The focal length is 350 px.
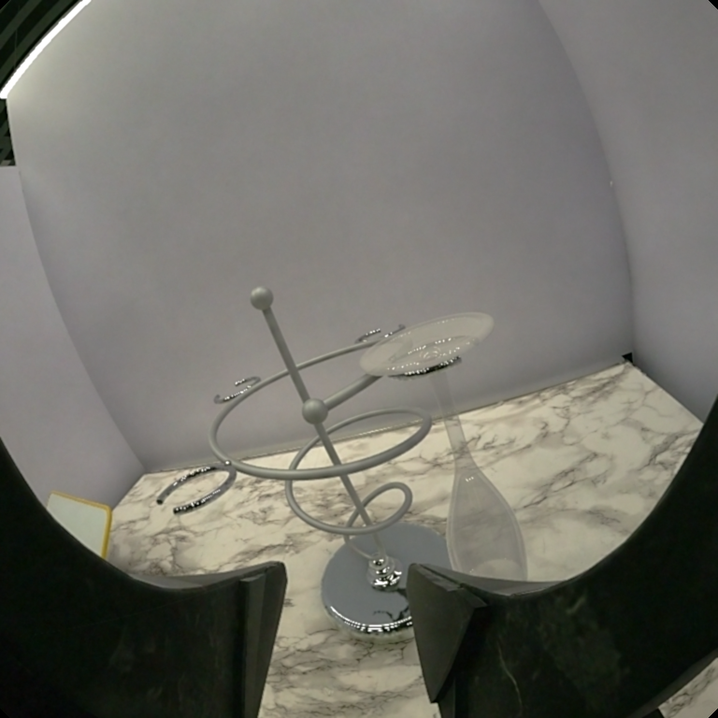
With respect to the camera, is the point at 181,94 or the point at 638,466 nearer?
the point at 638,466

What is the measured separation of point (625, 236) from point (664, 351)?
0.21 metres

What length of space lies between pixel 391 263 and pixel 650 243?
432 mm

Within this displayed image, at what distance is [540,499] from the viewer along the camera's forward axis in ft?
1.10

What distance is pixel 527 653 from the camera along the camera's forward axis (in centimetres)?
3.2

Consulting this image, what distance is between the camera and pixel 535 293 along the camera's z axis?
516 mm

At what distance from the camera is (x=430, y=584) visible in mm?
70

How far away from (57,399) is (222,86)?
748 millimetres

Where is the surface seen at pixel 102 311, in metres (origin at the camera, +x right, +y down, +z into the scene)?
(-0.572, -0.105, 0.618)

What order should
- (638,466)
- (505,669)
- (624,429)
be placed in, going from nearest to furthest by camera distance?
(505,669) < (638,466) < (624,429)

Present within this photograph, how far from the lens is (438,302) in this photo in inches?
21.35

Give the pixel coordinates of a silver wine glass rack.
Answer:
[380,559]

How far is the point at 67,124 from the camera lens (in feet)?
1.49

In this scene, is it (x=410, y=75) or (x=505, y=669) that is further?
(x=410, y=75)

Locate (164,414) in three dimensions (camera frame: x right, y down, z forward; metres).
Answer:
(-0.447, 0.128, 0.699)

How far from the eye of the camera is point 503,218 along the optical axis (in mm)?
479

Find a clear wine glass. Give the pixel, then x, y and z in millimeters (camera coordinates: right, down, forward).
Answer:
[476, 500], at (68, 82, 180)

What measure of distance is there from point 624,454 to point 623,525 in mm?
113

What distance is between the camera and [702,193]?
234 millimetres
